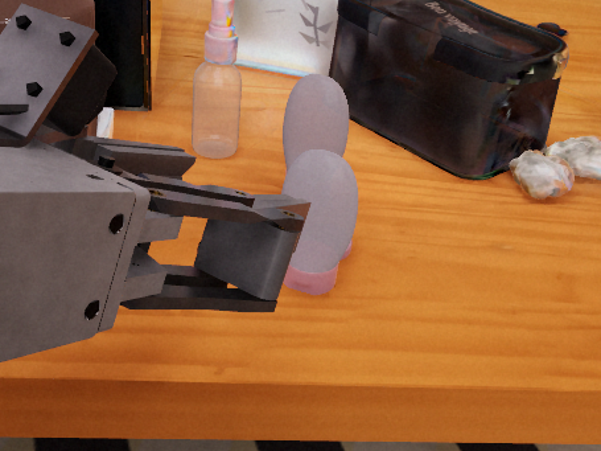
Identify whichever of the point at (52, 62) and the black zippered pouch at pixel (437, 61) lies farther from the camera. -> the black zippered pouch at pixel (437, 61)
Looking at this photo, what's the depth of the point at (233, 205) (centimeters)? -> around 21.9 cm
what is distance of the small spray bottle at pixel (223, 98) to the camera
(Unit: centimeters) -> around 48.5 cm
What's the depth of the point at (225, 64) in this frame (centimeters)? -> around 47.8 cm
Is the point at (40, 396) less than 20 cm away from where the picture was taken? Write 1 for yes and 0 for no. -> 0
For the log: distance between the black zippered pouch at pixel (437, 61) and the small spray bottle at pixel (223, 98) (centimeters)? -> around 15.5 cm
